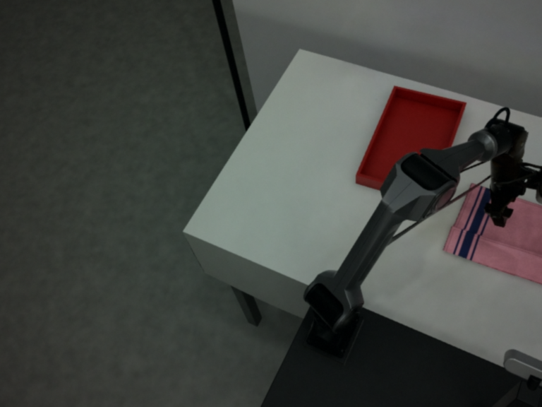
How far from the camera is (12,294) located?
7.291 feet

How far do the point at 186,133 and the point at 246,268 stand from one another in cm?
127.6

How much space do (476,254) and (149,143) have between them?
1.673 metres

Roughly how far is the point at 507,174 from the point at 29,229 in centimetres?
197.4

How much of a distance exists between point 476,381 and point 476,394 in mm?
25

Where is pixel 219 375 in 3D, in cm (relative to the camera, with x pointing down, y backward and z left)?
(60.6, -195.4, 18.0)

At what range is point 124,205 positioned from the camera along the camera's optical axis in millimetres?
2374

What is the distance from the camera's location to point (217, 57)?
2763 mm

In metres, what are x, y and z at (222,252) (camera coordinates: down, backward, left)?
(0.123, -1.393, 0.122)

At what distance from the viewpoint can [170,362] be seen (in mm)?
2000

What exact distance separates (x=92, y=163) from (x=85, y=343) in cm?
83.6

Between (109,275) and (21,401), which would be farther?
(109,275)

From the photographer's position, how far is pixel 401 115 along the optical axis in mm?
1506

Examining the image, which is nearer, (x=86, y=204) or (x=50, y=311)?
(x=50, y=311)

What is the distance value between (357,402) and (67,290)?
4.893 ft

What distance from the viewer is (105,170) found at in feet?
8.154

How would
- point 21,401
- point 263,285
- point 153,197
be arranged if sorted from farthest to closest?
point 153,197, point 21,401, point 263,285

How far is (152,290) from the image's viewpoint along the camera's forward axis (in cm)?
215.4

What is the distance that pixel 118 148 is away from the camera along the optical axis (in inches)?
100.03

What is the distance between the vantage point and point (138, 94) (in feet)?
8.861

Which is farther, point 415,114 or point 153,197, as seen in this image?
point 153,197

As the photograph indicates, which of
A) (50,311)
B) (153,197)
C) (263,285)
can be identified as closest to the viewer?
(263,285)

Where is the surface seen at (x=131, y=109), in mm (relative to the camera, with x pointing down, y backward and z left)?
(-452, -2657, 668)
